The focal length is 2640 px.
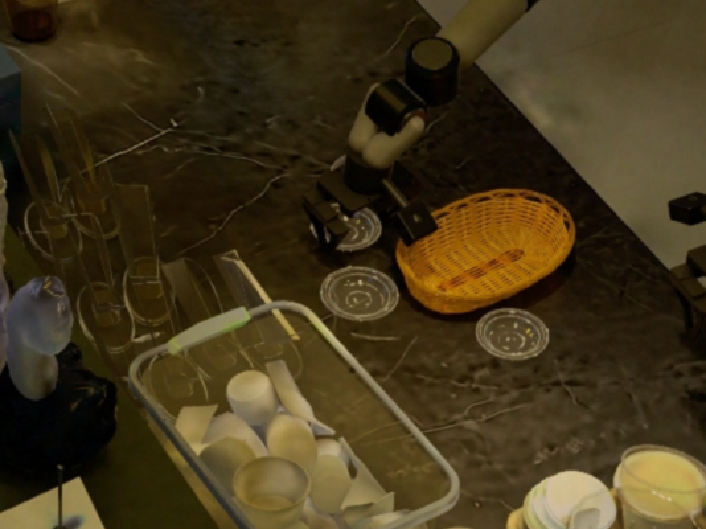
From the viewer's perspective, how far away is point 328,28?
3.51m

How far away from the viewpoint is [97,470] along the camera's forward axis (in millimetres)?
2656

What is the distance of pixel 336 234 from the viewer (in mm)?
3092

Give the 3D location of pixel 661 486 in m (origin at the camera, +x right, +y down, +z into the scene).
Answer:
(0.325, 0.233, 2.781)

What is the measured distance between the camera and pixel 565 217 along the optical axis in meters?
3.19

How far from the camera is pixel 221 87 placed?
3.40 metres

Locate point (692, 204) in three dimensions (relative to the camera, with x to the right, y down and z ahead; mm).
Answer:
(369, -65, 2883)

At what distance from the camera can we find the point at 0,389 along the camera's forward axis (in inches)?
103.66

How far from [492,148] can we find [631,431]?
0.51 m

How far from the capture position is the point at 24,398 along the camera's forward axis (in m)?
2.61

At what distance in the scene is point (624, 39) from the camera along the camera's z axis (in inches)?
195.48

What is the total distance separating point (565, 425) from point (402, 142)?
0.38 m

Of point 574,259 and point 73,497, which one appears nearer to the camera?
point 73,497

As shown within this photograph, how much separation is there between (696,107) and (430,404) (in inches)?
76.97

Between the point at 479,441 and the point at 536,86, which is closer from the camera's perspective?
the point at 479,441

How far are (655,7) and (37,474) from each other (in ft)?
8.71

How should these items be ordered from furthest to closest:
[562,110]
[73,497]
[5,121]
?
[562,110] > [5,121] > [73,497]
